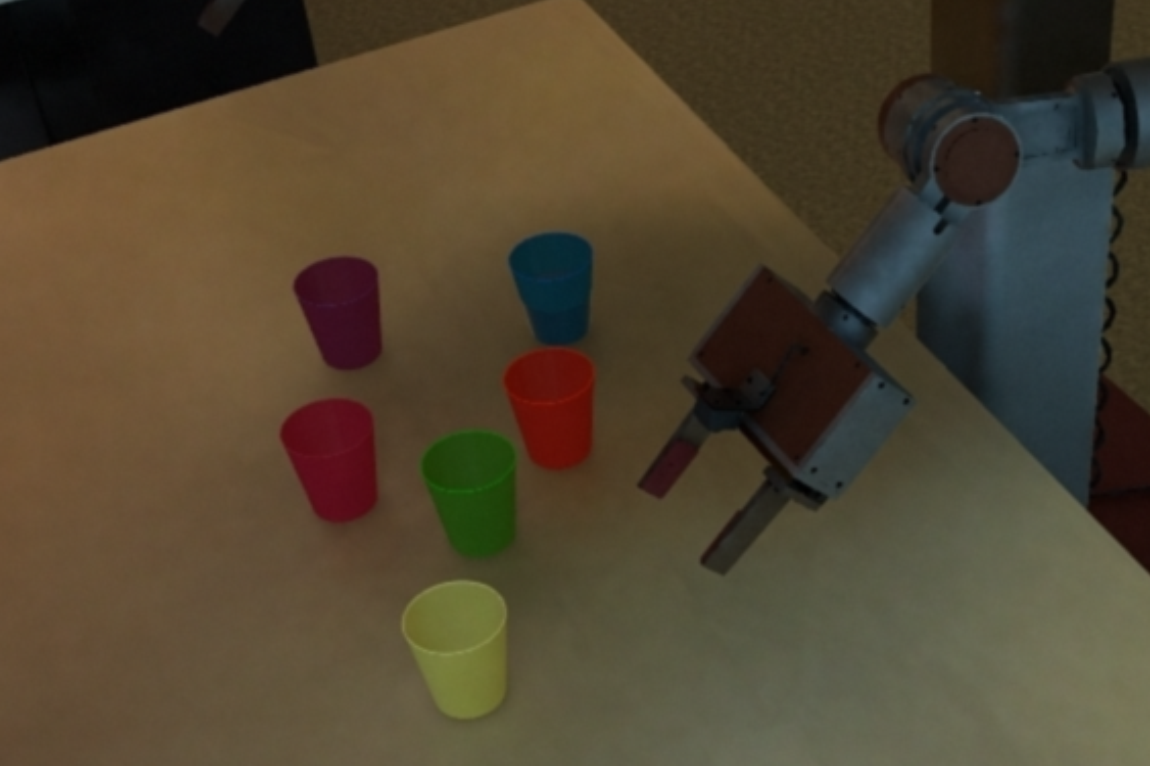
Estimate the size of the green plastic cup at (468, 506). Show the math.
Physical size ≈ 10.0 cm
Opposite edges: (468, 431), (468, 555)
Size in the image = 555 - 431 = 124 px
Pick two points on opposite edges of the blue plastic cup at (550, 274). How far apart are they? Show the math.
Physical size ≈ 10.3 cm
Opposite edges: (550, 232), (550, 345)
Size in the image = 345 - 232 = 113 px
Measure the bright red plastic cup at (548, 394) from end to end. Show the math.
Physical size ≈ 10.4 cm
Opposite edges: (548, 347), (548, 469)
Size in the image = 469 - 347 = 122 px
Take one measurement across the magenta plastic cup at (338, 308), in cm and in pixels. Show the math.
Physical size ≈ 10.3 cm
Opposite edges: (332, 257), (345, 369)
Size in the image = √((345 - 332)² + (369 - 257)²) = 113 px
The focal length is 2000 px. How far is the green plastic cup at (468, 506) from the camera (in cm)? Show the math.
Distance = focal length · physical size / size in the image = 2000 · 10.0 / 124 = 161.3 cm
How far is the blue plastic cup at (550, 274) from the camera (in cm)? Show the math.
Distance = focal length · physical size / size in the image = 2000 · 10.3 / 113 = 182.3 cm
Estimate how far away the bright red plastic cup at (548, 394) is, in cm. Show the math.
Distance = focal length · physical size / size in the image = 2000 · 10.4 / 122 = 170.5 cm
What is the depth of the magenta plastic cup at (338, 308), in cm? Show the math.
Distance = focal length · physical size / size in the image = 2000 · 10.3 / 113 = 182.3 cm
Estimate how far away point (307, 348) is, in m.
1.851
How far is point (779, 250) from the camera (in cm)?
192.7
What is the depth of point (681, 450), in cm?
135.3
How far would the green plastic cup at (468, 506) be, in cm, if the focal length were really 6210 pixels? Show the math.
Distance = focal length · physical size / size in the image = 6210 · 10.0 / 124 = 500.8 cm
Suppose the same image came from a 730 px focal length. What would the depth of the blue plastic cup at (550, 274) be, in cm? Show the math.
Distance = focal length · physical size / size in the image = 730 · 10.3 / 113 = 66.5 cm
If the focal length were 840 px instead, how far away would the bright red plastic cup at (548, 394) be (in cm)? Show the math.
Distance = focal length · physical size / size in the image = 840 · 10.4 / 122 = 71.6 cm
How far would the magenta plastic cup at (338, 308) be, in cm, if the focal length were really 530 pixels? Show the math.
Distance = focal length · physical size / size in the image = 530 · 10.3 / 113 = 48.3 cm
